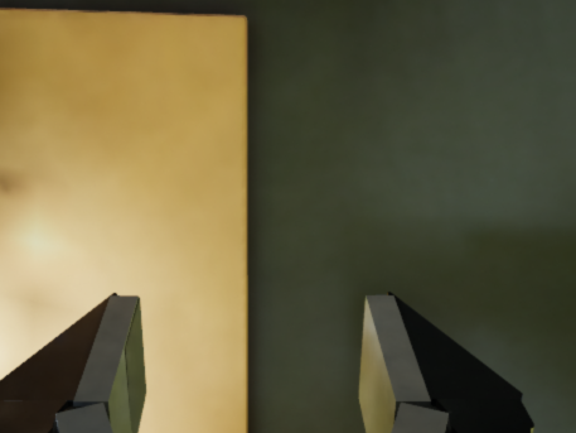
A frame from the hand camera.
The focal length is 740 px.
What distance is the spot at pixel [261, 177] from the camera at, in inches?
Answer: 8.0 inches
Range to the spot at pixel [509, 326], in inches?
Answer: 8.3 inches
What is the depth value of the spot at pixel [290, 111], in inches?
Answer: 7.7 inches
